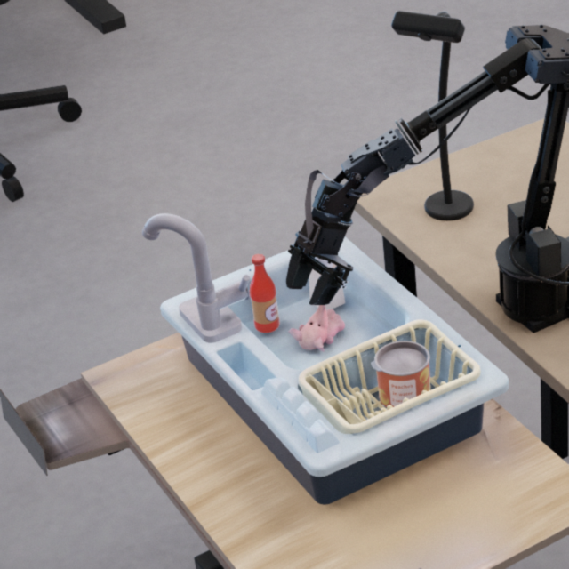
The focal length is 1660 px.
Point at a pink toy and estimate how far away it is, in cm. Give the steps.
Position in the image: (318, 321)
Edges: (309, 318), (331, 343)
Apparent span = sqrt((331 - 309)^2 + (343 - 318)^2) = 33 px
True span ≈ 4.3 cm
Distance = focal length * true span / apparent span = 1660 * 4.3 / 33 = 216.3 cm
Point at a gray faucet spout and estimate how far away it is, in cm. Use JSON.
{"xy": [161, 220], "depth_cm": 197.2}
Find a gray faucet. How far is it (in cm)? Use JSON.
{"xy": [201, 316], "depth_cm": 202.5}
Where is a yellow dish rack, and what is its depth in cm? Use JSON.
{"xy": [308, 384], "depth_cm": 193.3}
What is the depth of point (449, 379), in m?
1.975
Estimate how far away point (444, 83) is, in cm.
229.3
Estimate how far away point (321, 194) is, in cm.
200.6
